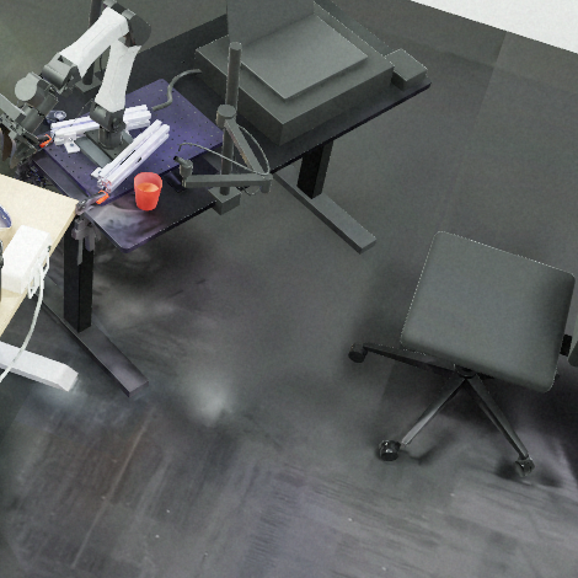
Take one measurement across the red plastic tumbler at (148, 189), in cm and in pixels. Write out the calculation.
True span ≈ 10.1 cm
Edge pixels: (148, 172), (148, 210)
Apparent span = 210 - 172 = 38 px
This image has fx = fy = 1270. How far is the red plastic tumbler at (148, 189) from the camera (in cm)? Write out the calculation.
Distance from the camera = focal length * true span / apparent span = 1270 * 10.1 / 38 = 337.6 cm
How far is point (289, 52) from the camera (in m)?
3.70
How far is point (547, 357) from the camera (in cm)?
360.4
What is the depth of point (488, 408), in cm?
390.7
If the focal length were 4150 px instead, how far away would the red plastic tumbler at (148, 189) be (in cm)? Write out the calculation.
Distance from the camera = focal length * true span / apparent span = 4150 * 10.1 / 38 = 1103.0 cm
